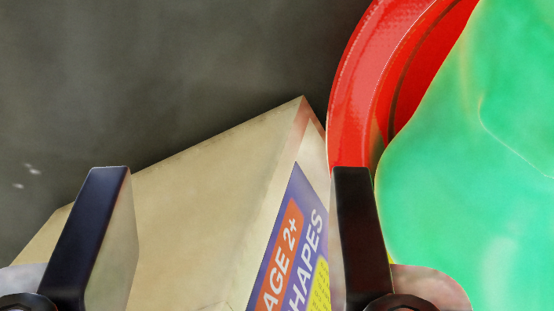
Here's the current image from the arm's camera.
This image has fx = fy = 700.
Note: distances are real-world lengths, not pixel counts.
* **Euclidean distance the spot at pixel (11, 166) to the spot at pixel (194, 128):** 98 mm
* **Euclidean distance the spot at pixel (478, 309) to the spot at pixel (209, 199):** 95 mm
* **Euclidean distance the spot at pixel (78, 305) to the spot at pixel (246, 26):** 194 mm
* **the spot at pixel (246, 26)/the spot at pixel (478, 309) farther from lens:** the spot at pixel (246, 26)
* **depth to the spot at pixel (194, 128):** 306 mm
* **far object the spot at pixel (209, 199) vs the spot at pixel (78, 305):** the spot at pixel (209, 199)
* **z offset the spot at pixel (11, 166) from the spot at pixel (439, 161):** 119 mm
